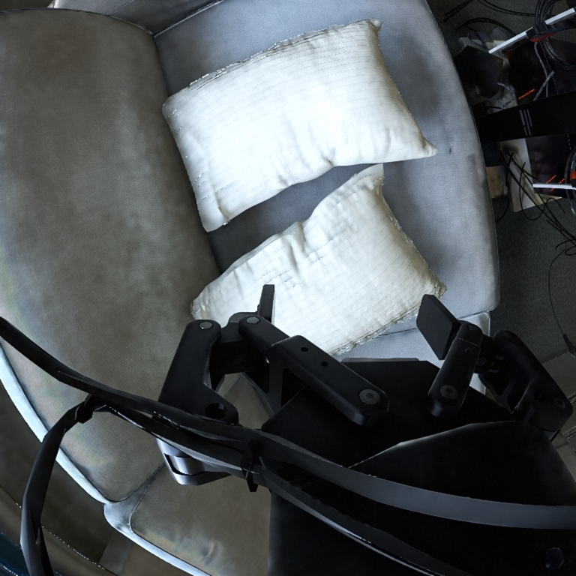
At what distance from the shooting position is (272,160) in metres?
0.40

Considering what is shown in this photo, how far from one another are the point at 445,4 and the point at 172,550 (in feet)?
5.95

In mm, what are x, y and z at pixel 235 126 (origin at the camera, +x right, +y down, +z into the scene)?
(-77, -238, 378)

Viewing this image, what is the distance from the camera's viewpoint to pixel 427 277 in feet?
1.54

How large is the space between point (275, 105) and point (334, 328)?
353 millimetres

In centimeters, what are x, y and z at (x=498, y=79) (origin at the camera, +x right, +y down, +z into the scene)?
(58.4, -57.8, 50.7)

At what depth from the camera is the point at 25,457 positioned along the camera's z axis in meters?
0.45

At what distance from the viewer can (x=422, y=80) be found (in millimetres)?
428

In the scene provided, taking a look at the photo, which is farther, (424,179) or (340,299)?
(424,179)

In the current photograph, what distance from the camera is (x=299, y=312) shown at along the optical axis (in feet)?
1.49

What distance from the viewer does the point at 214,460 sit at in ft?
0.14

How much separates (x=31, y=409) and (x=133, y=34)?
711 mm

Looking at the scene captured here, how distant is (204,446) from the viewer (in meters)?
0.05

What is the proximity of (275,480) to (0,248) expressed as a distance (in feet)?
1.42

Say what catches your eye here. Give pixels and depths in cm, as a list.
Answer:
- white cushion (277, 133): 37.5 cm

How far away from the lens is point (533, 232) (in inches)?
34.08

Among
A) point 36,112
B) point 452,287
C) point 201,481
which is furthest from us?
point 452,287

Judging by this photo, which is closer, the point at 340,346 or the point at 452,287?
the point at 340,346
